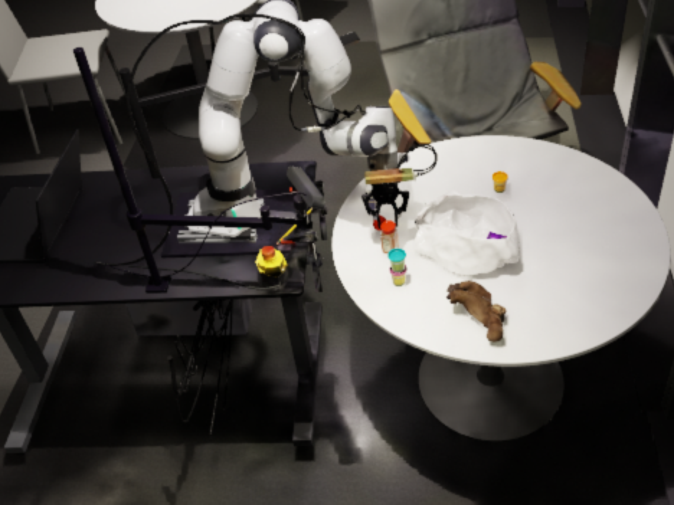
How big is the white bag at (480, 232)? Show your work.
True size ≈ 29.4 cm
Edges: (418, 232), (518, 232)
Size in pixels = 518 - 418 = 100 px
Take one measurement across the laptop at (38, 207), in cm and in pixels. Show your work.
True size ≈ 41.6 cm
Edges: (4, 263), (79, 143)
Size in pixels = √((79 - 4)² + (263 - 143)²) = 142 px
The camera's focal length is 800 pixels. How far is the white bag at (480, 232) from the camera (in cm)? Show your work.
Depth = focal length × true size / size in pixels = 800 × 29.4 / 100 = 235.2 cm
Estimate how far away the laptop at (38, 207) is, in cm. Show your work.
Depth = focal length × true size / size in pixels = 800 × 41.6 / 142 = 234.4 cm
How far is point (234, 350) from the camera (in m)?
3.078
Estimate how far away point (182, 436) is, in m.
2.791
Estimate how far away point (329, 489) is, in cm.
260.3
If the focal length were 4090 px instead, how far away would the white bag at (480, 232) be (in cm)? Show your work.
Depth = focal length × true size / size in pixels = 4090 × 29.4 / 100 = 1202.5 cm
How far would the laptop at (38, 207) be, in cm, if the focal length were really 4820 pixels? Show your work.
Depth = focal length × true size / size in pixels = 4820 × 41.6 / 142 = 1412.1 cm
